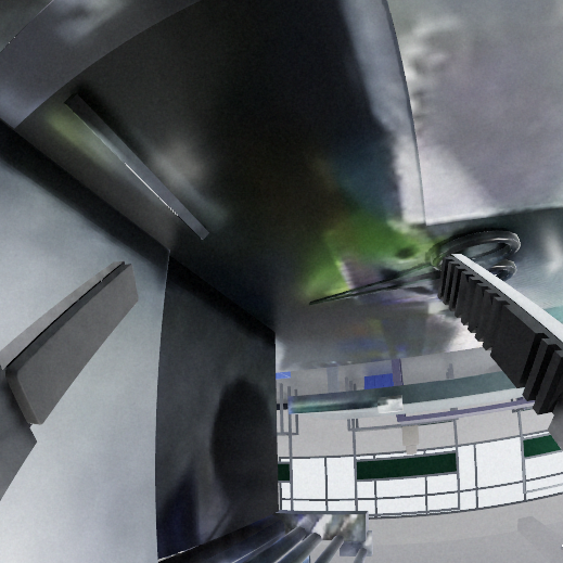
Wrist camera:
**Question:** How far left/right must the TCP travel to sit in line with the long grey bar located at 186,217? In centimetres, please.
**Answer:** 5.3 cm to the left

**Question:** How far left/right must the TCP travel to sit in line with the point at 335,521? In centimetres, please.
**Answer:** 5.5 cm to the right

**Question:** How far left/right must the TCP travel to sit in line with the point at 487,50? In centimetres, please.
**Answer:** 7.2 cm to the right

